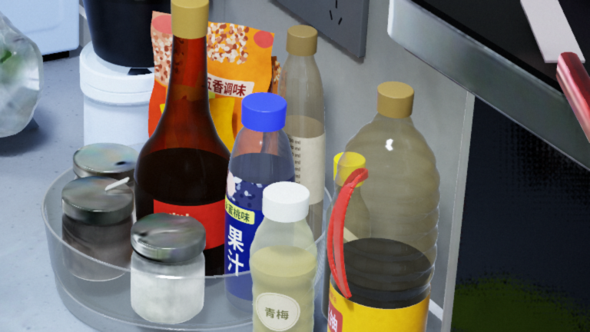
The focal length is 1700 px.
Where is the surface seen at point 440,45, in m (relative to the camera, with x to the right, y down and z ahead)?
(0.094, -0.078, 1.093)

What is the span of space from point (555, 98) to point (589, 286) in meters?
0.228

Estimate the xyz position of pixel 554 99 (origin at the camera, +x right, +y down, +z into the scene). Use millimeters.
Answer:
(153, -39, 1001)

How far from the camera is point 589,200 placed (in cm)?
116.5

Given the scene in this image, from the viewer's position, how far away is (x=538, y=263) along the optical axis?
1232 mm

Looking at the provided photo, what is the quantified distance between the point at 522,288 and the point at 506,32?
26.5 cm

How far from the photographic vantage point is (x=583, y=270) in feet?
3.895

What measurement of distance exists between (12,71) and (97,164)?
18.9 centimetres

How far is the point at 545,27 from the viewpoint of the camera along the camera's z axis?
1.027 m

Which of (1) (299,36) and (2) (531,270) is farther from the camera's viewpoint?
(1) (299,36)

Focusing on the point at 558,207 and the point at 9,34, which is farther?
the point at 9,34

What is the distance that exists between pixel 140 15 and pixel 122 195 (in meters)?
0.241

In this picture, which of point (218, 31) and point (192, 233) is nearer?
point (192, 233)

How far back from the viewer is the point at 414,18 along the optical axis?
111.3 cm

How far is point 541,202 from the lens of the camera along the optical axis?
1213 mm

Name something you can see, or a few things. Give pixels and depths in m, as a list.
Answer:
- small juice bottle (280,272): 1.438 m
- large sauce bottle (383,293): 1.381 m

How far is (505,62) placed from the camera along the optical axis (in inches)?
40.76

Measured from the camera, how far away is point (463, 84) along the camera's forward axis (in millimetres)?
1079
